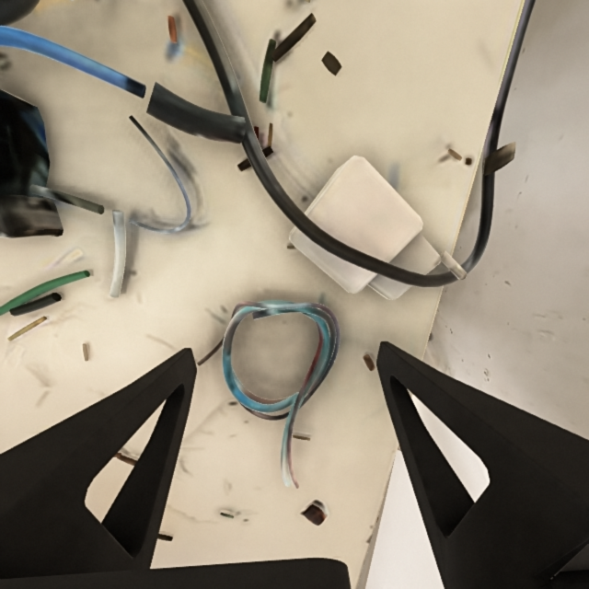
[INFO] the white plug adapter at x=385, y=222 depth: 9.1 cm
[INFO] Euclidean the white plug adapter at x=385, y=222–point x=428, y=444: 8.0 cm
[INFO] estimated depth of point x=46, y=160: 9.8 cm
